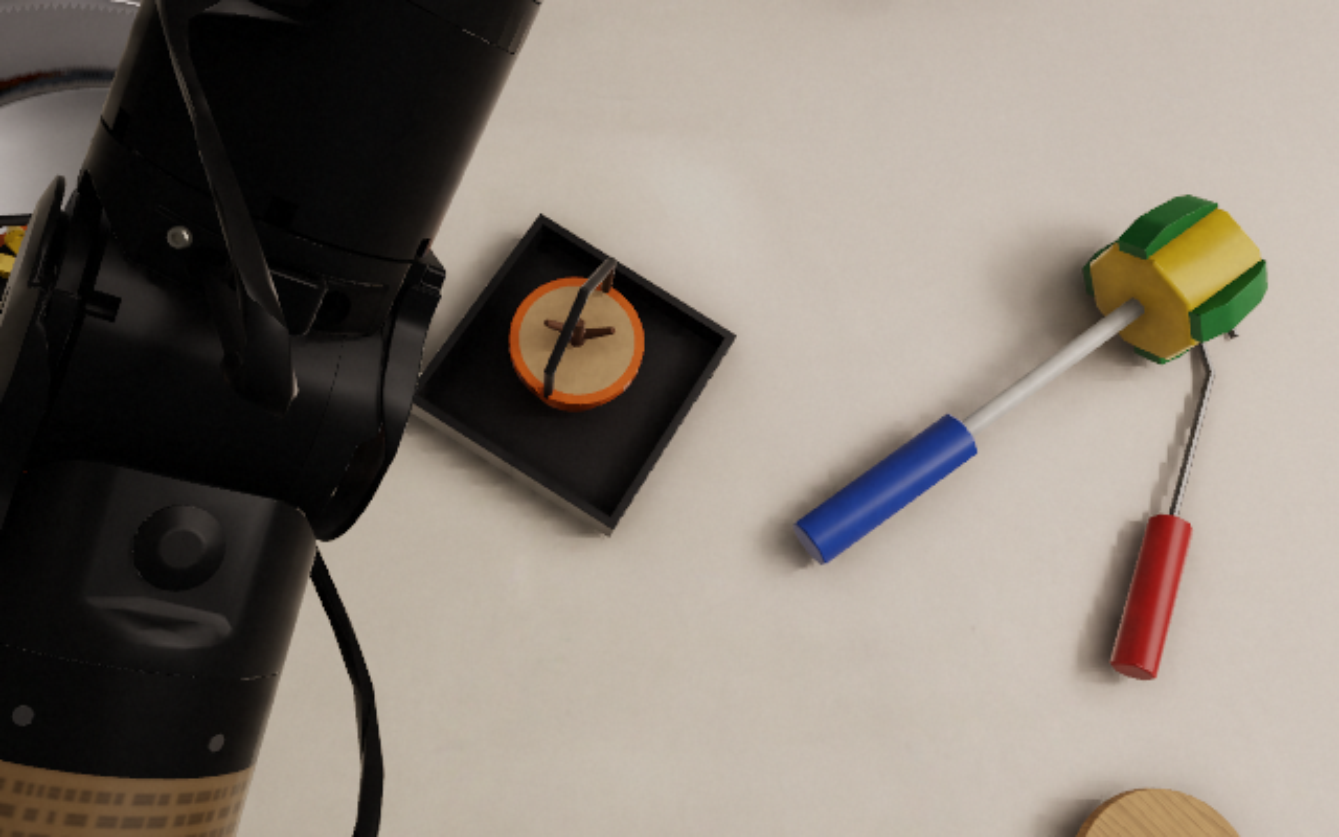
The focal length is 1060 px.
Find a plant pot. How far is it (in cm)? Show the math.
Pixel: (586, 367)
Edges: (514, 368), (637, 317)
Apparent span = √((637 - 514)² + (368 - 317)²) = 133 px
Physical span ≈ 5.6 cm
Depth = focal length × physical span / apparent span = 1060 × 5.6 / 133 = 44.6 cm
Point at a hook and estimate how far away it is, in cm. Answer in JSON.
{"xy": [1145, 597], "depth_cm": 46.9}
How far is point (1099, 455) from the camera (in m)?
0.505
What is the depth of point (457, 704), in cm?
43.5
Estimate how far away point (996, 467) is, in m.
0.496
